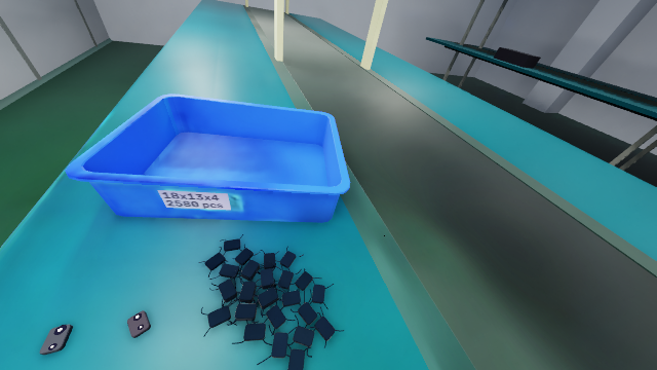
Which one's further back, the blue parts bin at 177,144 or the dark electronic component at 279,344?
The blue parts bin.
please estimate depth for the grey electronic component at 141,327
Around 187 millimeters.
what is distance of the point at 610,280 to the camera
Around 323 millimeters.
